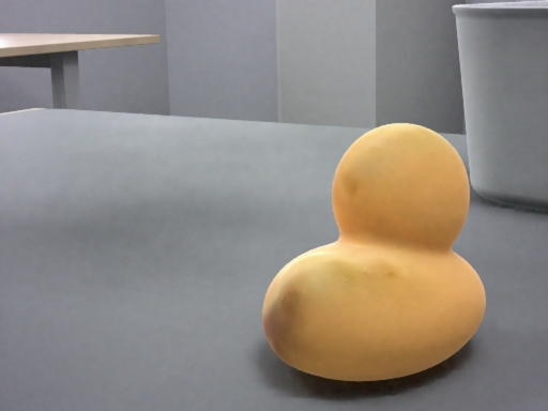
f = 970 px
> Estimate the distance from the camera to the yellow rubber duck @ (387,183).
26.3 centimetres
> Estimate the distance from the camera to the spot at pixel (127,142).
68.2 centimetres
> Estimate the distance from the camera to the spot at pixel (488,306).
32.1 centimetres
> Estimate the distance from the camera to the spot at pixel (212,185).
52.7 centimetres
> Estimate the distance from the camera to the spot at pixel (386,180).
26.3 centimetres
